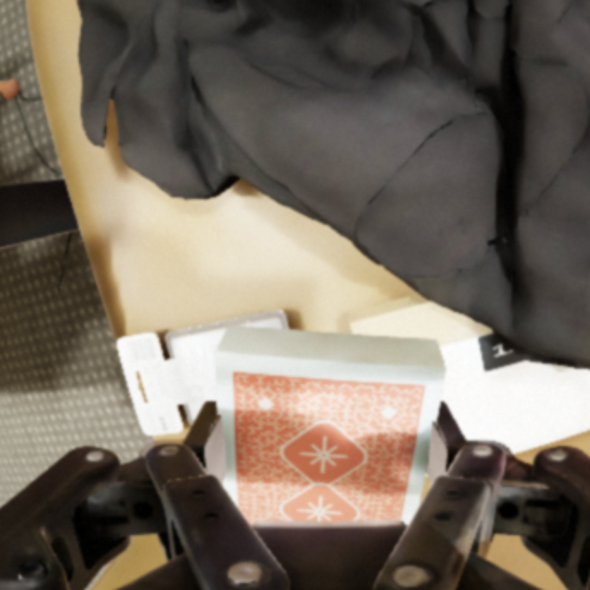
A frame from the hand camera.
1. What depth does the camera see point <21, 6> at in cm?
The depth is 93 centimeters.
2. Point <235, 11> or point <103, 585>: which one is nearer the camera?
Point <235, 11> is closer to the camera.
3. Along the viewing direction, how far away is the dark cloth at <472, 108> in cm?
Around 28 centimeters.
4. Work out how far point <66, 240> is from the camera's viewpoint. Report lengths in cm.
Close to 103 centimeters.
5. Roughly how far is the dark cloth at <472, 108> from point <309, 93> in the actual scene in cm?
Roughly 9 centimeters in a straight line.
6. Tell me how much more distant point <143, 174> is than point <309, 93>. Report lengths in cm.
Approximately 9 centimeters.
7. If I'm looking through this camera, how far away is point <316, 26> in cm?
It's about 32 centimeters away.
